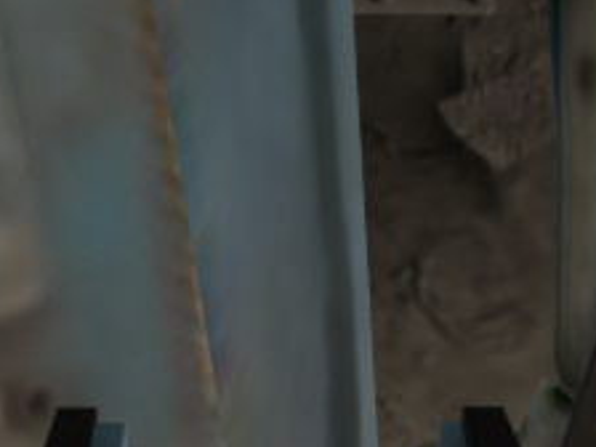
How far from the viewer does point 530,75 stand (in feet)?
3.461

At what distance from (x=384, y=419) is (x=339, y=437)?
1053 mm

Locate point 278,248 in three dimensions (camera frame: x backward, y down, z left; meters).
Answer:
(-0.205, 0.004, 0.003)

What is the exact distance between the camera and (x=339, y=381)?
0.269 meters

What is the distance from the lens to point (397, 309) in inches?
48.26

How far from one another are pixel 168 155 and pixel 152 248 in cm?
1.3

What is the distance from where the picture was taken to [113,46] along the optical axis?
14.4cm

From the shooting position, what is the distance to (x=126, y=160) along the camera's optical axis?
6.00 inches

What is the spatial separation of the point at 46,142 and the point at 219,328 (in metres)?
0.039

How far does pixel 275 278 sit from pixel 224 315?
0.098 ft

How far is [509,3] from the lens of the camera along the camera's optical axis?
1.023 meters

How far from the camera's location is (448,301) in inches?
47.51

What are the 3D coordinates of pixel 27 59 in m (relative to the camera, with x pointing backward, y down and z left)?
(-0.143, -0.018, 0.030)

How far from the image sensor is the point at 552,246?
1.145 meters

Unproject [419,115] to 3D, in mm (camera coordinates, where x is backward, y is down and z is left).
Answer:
(-1100, -91, -102)

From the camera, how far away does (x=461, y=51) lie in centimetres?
105.6

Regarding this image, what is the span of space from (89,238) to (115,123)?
1.6 cm
